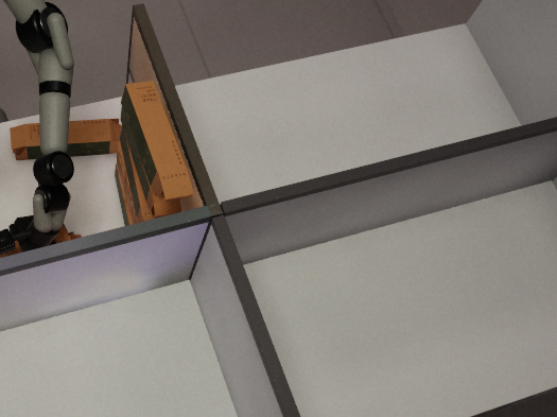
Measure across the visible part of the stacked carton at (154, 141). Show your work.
Actual size ≈ 8.1 cm
Opposite edges: (136, 148), (173, 135)
Size in pixels = √((173 - 136)² + (148 - 135)²) = 39 px
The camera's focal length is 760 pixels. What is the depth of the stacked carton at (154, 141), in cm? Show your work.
Depth = focal length × actual size / size in pixels = 760 × 8.1 / 39 = 157.8 cm
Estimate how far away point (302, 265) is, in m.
1.84
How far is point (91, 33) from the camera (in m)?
2.92
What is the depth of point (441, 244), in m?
1.90
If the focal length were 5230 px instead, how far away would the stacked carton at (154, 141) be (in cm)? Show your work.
Depth = focal length × actual size / size in pixels = 5230 × 8.1 / 39 = 1086.2 cm
